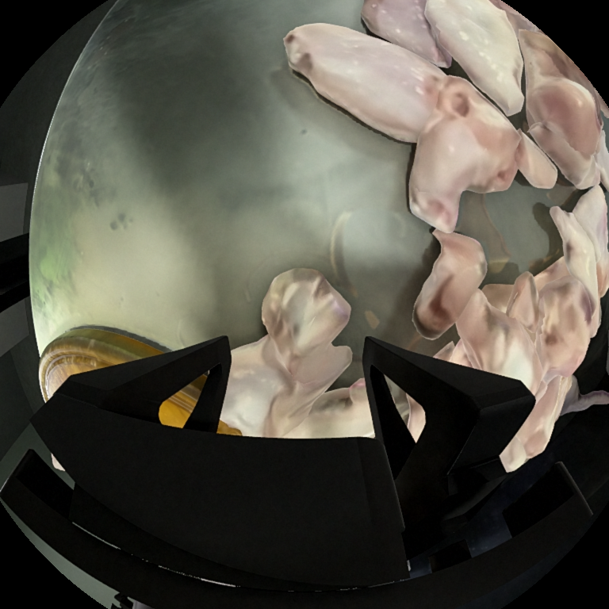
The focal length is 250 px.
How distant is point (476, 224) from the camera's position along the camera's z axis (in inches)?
4.25

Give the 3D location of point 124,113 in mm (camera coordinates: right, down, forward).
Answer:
(-99, -105, 82)

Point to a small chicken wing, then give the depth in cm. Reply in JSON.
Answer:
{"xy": [477, 138], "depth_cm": 6.4}

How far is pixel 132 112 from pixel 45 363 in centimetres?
20.3

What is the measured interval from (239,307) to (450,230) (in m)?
0.111

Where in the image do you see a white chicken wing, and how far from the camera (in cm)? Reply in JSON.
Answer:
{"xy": [487, 89], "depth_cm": 5.7}

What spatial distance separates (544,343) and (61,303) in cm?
31.2

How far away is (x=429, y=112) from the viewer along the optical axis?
7.3 centimetres

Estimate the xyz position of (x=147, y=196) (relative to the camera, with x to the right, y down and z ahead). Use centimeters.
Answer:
(-8.1, -5.6, 10.3)

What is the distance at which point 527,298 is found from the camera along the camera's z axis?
8.7 centimetres

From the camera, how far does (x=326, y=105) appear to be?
8.8cm

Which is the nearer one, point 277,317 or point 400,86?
point 400,86

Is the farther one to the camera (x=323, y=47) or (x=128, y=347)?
(x=128, y=347)

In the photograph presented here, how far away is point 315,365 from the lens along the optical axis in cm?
10.5

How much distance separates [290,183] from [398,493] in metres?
0.129

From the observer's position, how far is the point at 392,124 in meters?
0.081

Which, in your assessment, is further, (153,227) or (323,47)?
(153,227)

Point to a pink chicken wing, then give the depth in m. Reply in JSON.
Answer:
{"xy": [262, 374], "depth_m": 0.129}

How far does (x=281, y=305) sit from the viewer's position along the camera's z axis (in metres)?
0.111

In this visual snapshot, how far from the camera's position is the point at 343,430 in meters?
0.125
